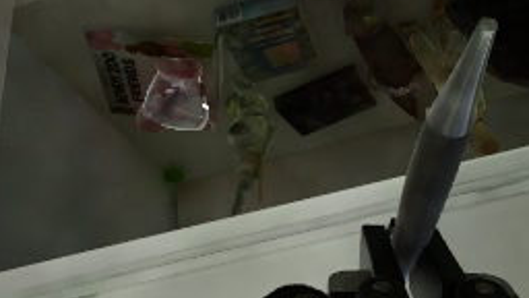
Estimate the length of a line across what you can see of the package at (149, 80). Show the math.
Physical span ≈ 14.3 cm
Edge pixels: (99, 78), (221, 84)
Span in the image = sqrt((221 - 99)^2 + (84 - 78)^2) = 122 px
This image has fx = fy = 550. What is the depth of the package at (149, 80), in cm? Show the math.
Distance = focal length * physical span / span in the image = 550 * 14.3 / 122 = 64.5 cm
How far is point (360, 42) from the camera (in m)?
0.59
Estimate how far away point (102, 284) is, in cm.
31.6
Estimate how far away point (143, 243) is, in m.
0.35
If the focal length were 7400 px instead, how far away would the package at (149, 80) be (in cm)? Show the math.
Distance = focal length * physical span / span in the image = 7400 * 14.3 / 122 = 867.4 cm
